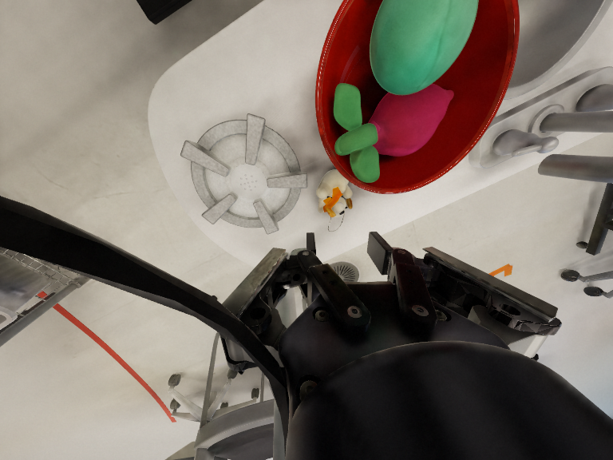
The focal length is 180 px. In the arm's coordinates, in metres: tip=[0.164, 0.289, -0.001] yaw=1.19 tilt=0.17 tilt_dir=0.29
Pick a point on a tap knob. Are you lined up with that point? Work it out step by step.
Tap knob: at (525, 143)
Spot straight below the gripper: (323, 207)
Gap right in the picture: about 0.222 m
Gap up in the picture: about 0.076 m
Picture right, in the arm's axes = (cos(yaw), sin(yaw)) = (cos(1.19), sin(1.19)) = (0.372, 0.928)
Picture up, in the arm's axes = (-sin(yaw), cos(yaw)) = (-0.928, 0.372)
Move = gap right * picture right + gap up * picture up = 0.222 * (0.372, 0.928) + 0.076 * (-0.928, 0.372) = (0.012, 0.234) m
New position = tip + move = (0.164, 0.289) + (0.012, 0.234) = (0.176, 0.523) m
Length of the move = sqrt(0.012^2 + 0.234^2) = 0.234 m
Lined up (within 0.02 m)? 0.234 >= 0.02, so no
